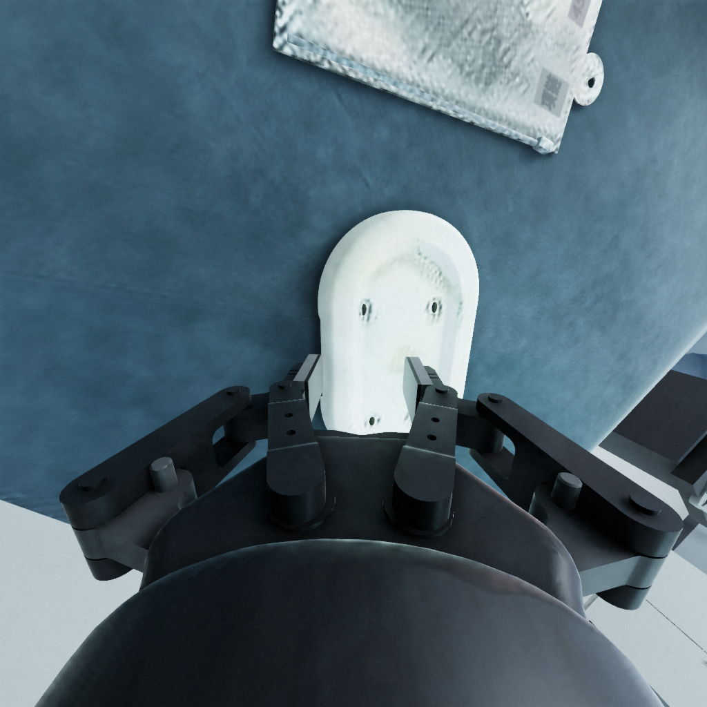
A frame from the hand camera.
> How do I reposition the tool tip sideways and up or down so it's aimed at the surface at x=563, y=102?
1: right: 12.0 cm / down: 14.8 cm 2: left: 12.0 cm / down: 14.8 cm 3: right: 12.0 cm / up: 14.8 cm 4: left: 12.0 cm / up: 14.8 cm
3
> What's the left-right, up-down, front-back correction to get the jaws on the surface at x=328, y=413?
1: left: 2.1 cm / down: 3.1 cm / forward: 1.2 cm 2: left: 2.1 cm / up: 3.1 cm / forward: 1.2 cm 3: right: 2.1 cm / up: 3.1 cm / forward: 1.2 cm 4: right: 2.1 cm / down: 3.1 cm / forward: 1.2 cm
1
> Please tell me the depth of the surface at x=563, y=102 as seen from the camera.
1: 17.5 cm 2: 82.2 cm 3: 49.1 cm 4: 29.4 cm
1
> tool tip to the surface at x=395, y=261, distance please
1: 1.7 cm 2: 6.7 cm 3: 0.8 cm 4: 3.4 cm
2
